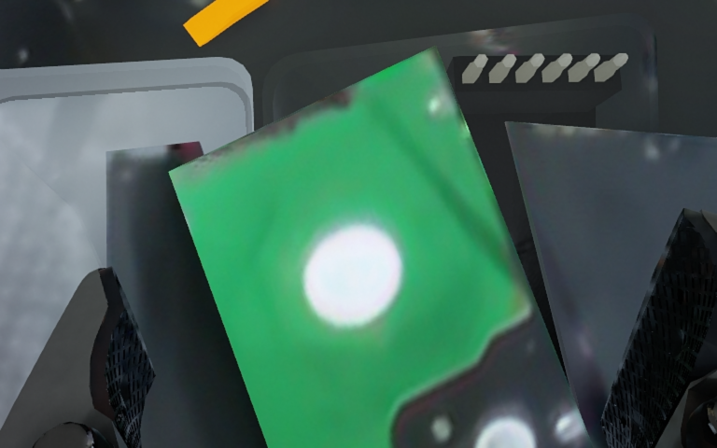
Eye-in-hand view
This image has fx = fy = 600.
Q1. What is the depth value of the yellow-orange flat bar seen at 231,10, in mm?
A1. 196

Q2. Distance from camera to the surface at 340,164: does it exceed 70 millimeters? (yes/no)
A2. Yes

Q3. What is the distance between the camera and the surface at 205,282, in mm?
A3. 142

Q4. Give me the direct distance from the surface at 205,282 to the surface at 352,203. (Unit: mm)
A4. 40

